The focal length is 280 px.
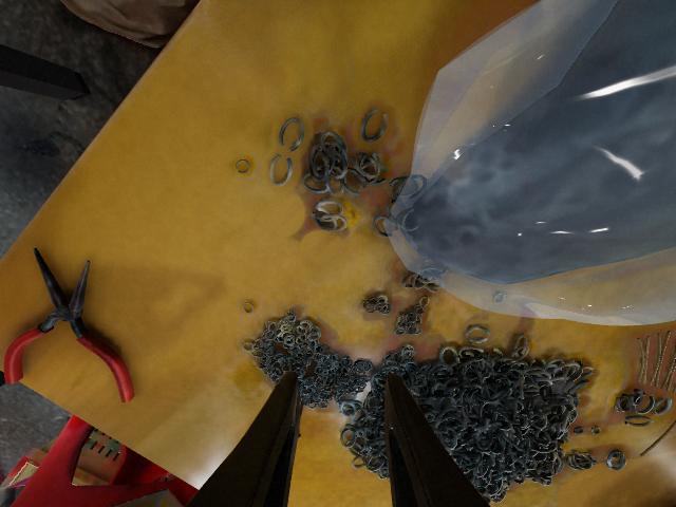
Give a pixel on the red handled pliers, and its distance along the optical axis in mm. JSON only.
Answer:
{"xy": [14, 359], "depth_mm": 204}

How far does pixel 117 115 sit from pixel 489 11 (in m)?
0.218

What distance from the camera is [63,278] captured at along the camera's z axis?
0.634 ft

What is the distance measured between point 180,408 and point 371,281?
0.634 ft

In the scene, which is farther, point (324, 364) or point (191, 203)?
point (324, 364)

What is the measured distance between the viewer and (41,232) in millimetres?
183

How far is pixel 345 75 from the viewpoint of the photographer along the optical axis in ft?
0.520

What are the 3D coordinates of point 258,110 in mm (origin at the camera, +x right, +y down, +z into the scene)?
(-47, -84, 163)

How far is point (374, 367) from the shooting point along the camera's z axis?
223 millimetres

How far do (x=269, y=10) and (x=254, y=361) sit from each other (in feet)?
0.751

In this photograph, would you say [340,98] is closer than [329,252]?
Yes

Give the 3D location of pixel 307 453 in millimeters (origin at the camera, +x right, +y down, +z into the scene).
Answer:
(-27, 182, 252)

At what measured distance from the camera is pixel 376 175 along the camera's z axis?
0.168 meters

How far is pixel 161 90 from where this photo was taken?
159 millimetres

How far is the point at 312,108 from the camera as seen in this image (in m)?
0.163

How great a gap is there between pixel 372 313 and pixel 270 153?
0.423 ft

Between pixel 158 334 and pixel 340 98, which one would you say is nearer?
pixel 340 98

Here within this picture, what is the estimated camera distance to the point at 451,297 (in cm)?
20.5
